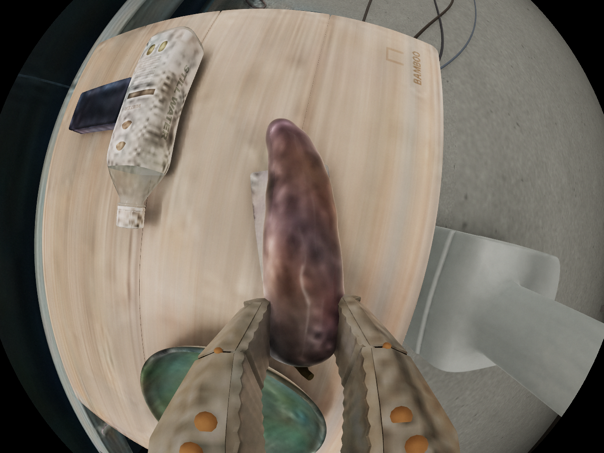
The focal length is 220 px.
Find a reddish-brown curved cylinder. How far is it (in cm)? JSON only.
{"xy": [299, 340], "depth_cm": 9.0}
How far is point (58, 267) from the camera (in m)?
0.203
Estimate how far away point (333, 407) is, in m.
0.200
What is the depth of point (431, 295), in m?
0.493
